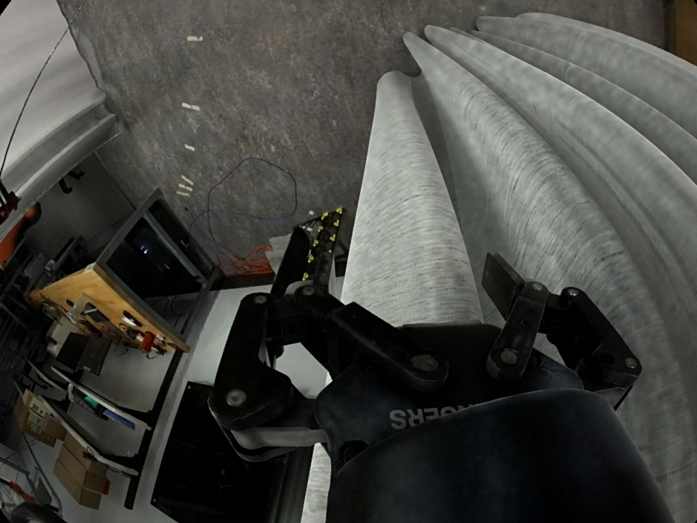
- distance from the surface at 669,266 to the surface at 328,332 (inches): 6.6
- depth offset the surface at 294,30 relative to the surface at 360,426 (inches): 37.2
- the surface at 669,266 observed depth (inches): 3.3
- the surface at 537,99 depth value (inches): 8.2
- camera range to the surface at 246,489 (inches): 42.1
- more remote of the surface at 550,484 and the surface at 328,332: surface at 328,332
- distance the surface at 550,484 to the surface at 537,99 (inches): 11.7
